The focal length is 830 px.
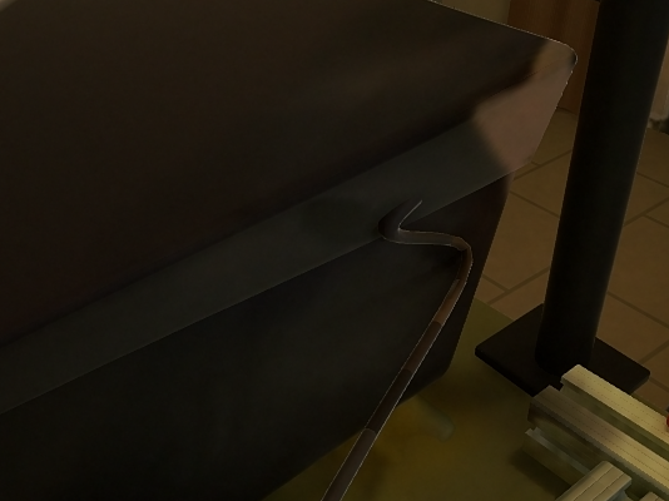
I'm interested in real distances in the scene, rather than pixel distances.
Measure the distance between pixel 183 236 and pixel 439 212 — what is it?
155 mm

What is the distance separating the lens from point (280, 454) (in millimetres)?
375

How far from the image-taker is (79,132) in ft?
1.00

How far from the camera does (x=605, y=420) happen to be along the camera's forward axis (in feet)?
1.29

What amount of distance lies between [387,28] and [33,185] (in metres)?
0.16

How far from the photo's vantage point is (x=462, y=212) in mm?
385

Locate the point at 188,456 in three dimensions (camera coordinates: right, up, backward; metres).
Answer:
(-0.059, -0.084, -0.331)

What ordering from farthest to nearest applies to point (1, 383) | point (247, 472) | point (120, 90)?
point (247, 472) > point (120, 90) > point (1, 383)

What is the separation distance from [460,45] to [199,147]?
113mm

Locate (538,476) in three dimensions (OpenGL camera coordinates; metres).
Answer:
(0.099, -0.110, -0.403)

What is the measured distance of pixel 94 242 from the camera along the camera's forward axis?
0.814 feet

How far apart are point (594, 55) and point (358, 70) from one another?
10.6 cm

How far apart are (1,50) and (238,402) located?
0.616 feet

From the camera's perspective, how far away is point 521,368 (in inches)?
17.88

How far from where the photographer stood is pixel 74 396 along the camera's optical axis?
0.902ft

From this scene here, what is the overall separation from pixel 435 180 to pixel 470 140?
23mm

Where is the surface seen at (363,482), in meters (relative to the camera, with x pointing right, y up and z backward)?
(0.014, -0.114, -0.402)

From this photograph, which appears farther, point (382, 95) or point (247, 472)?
point (247, 472)

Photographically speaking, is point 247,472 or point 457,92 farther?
point 247,472

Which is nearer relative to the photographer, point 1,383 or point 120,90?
point 1,383

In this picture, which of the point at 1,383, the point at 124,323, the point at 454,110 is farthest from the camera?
the point at 454,110

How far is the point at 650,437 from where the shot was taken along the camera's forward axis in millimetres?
375

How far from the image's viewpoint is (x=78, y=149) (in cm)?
29.4
